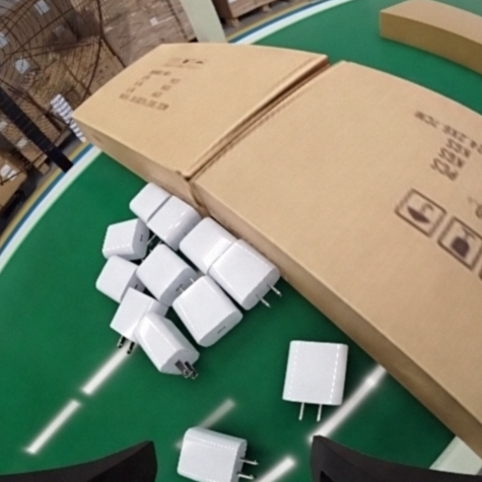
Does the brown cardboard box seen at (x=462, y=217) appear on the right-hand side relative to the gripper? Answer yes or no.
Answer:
Yes
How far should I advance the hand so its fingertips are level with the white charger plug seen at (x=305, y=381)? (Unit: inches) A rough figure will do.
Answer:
4 inches
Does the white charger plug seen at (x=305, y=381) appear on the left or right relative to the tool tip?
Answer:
Right
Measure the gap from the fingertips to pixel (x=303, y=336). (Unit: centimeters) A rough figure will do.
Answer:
14 centimeters
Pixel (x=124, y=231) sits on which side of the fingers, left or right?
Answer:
Left
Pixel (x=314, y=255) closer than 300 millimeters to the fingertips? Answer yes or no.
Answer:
Yes
